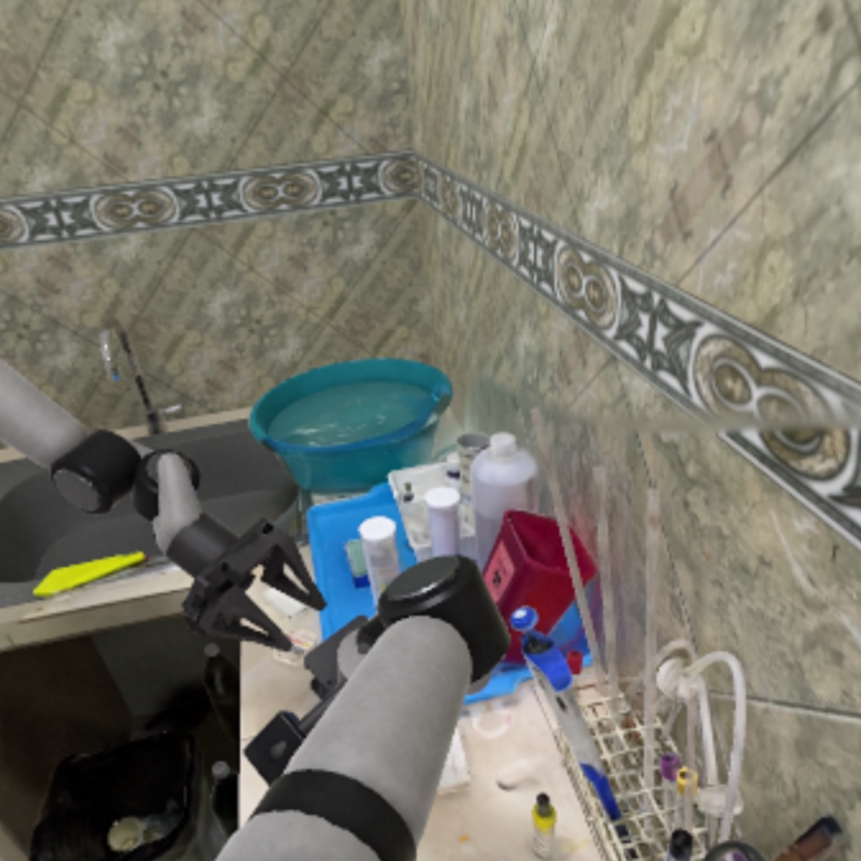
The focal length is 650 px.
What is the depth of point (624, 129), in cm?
49.4
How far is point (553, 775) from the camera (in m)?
0.663
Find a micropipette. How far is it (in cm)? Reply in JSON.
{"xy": [558, 701], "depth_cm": 48.7}
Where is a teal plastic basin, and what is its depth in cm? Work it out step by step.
Location: (384, 427)
Edge pixels: (247, 426), (439, 426)
Size in the image = 439 - 247 = 192 px
Actual size: about 32.0 cm
Depth = focal length * actual size / size in the image = 650 * 32.0 / 192 = 108.3 cm
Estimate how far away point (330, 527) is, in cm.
103.7
